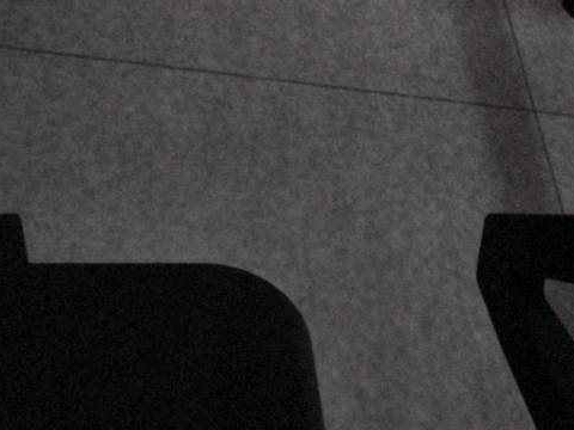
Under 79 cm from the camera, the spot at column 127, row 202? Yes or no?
yes
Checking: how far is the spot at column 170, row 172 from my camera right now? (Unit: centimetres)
About 39.0 cm from the camera.
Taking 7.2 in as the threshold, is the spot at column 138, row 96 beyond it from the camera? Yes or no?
yes
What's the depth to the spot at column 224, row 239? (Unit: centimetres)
Somewhere near 37.9 cm.
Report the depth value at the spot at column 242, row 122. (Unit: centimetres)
Roughly 42.3 cm.
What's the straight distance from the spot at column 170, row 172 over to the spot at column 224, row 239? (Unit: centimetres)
My estimate is 6.1 cm.
